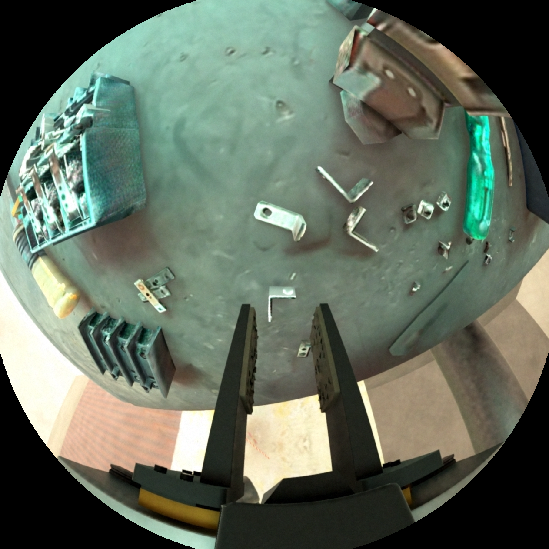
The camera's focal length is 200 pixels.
Input: From this vantage point, how far off is the green screwdriver at [474, 228], in centimeters? Just the number.
Output: 7
Input: What's the camera-distance offset of the surface at [446, 374] beyond the surface at [326, 376], in centimeters? Just the number.
Output: 18
Input: please estimate depth for the surface at [114, 341]
In centimeters, please. Just the number.
Output: 12
Input: Tell me how far into the scene the dark ribbed terminal block at [146, 356] sits, measured from the camera. In centimeters, please. Just the number.
Output: 12
Input: The surface at [91, 325] is less than 6 cm from camera, true? Answer yes or no.
Output: no
Input: Which is further into the scene, the surface at [161, 344] or the surface at [378, 92]?
Output: surface at [161, 344]
Input: How far into the scene is the surface at [169, 278], counting from the camera, in centimeters? Just the number.
Output: 11
Input: Estimate the distance that separates the dark ribbed terminal block at [146, 356] and the green screwdriver at [474, 228]. In centimeters, please. Just the number.
Output: 24
